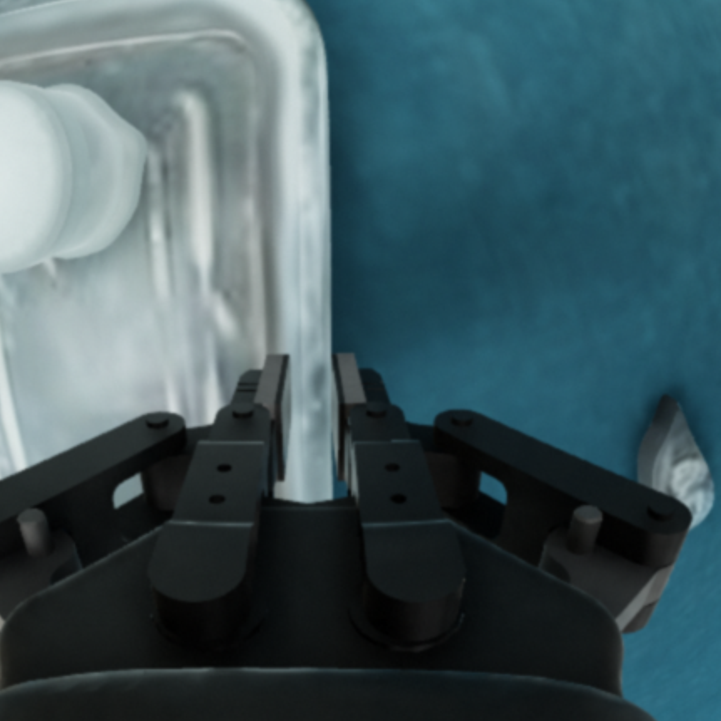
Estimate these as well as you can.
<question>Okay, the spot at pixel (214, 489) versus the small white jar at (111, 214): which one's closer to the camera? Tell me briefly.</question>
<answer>The spot at pixel (214, 489), by the look of it.</answer>
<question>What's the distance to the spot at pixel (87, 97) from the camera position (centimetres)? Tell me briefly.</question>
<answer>The spot at pixel (87, 97) sits about 13.3 centimeters away.</answer>
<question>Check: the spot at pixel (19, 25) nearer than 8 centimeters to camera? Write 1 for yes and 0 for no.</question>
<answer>0</answer>
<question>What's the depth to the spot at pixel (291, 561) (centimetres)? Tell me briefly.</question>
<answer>About 7.5 centimeters.</answer>
